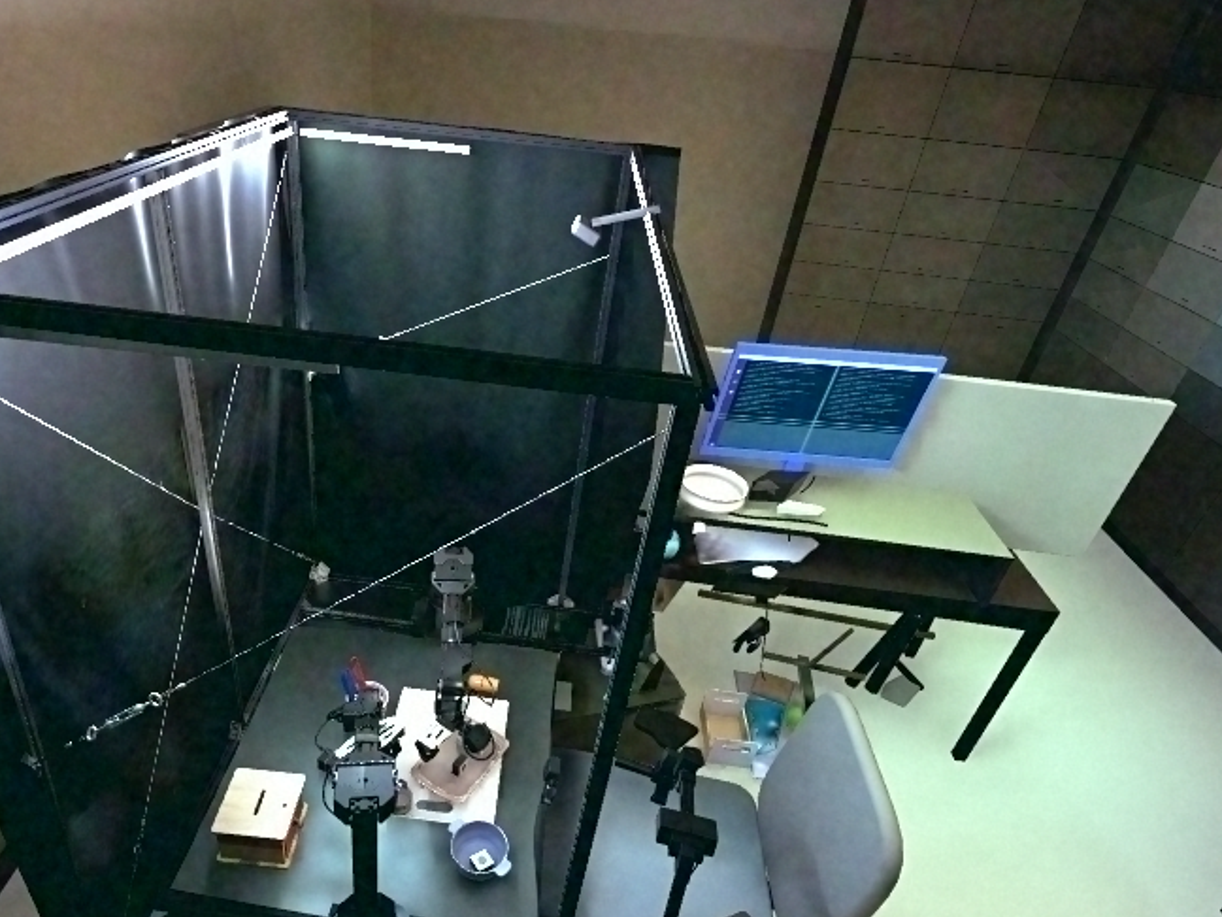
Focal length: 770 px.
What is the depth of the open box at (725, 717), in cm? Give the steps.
Physical size ~ 27.7 cm
Edges: (722, 690), (733, 766)
Apparent size = sqrt((733 - 722)**2 + (766 - 690)**2) = 77 px
Distance = focal length * physical size / apparent size = 770 * 27.7 / 77 = 277.0 cm
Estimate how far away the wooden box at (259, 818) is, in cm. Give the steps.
Physical size ~ 17.2 cm
Edges: (216, 814), (303, 823)
Apparent size = sqrt((303 - 216)**2 + (823 - 814)**2) = 87 px
Distance = focal length * physical size / apparent size = 770 * 17.2 / 87 = 152.2 cm
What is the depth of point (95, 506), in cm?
113.6
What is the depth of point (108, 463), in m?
1.158
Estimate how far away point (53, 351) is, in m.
1.019
